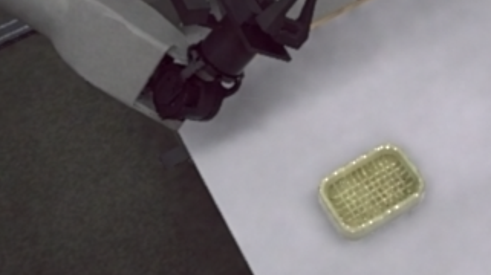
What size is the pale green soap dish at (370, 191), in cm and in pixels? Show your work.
Actual size: about 12.7 cm
Edge pixels: (328, 217), (414, 165)
Size in pixels = sqrt((414 - 328)^2 + (217 - 165)^2) = 100 px
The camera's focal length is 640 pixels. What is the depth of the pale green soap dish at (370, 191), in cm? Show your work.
Distance from the camera = focal length * actual size / size in pixels = 640 * 12.7 / 100 = 81.3 cm
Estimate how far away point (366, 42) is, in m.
0.955
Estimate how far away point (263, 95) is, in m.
0.925
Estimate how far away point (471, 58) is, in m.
0.921
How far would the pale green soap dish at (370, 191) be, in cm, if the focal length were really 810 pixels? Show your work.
Distance from the camera = focal length * actual size / size in pixels = 810 * 12.7 / 100 = 102.9 cm
